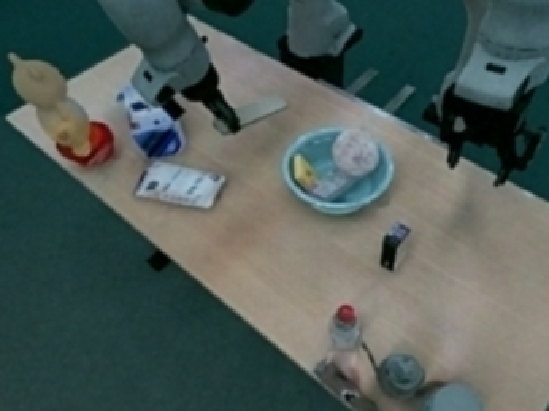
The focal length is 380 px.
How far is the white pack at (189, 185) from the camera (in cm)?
90.7
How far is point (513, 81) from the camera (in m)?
0.40
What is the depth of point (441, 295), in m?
0.74
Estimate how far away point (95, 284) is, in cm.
156.5
